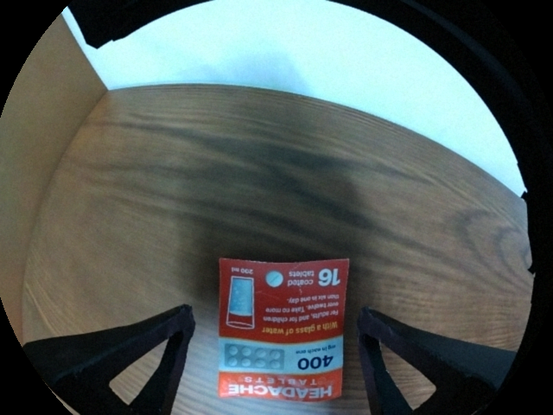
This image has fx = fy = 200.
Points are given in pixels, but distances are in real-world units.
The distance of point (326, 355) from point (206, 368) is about eighty-nine millimetres.
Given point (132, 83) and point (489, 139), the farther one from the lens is point (132, 83).
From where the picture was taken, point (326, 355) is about seventy-nine millimetres away.
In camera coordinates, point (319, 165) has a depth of one hundred fifty-nine millimetres.
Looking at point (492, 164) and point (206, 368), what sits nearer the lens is point (206, 368).
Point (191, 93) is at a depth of one hundred ninety-two millimetres.
